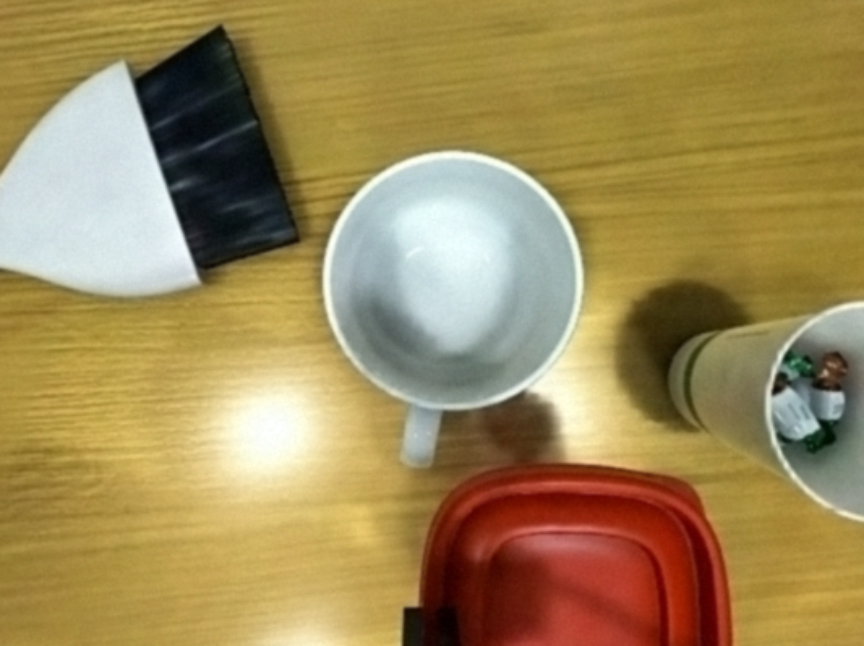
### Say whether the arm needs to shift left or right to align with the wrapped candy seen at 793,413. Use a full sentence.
Aligning the TCP with the wrapped candy seen at 793,413 requires a shift to the right.

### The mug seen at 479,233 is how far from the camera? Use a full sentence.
The camera's distance to the mug comes out to 0.31m.

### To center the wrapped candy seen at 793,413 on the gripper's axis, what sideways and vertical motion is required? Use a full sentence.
The in-plane displacement from the gripper axis to the wrapped candy seen at 793,413 amounts to 0.18m to the right and 0.07m up.

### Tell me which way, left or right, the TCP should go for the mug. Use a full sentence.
The lateral correction needed for the mug is to the right.

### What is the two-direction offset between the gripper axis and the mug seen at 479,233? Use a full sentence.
To line the gripper up with the mug seen at 479,233 in its own frame, it should move 0.03m to the right and 0.17m up.

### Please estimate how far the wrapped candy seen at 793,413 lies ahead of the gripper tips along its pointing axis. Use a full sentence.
Along the gripper's pointing direction, the wrapped candy seen at 793,413 lies ahead of the fingertips by 0.06m.

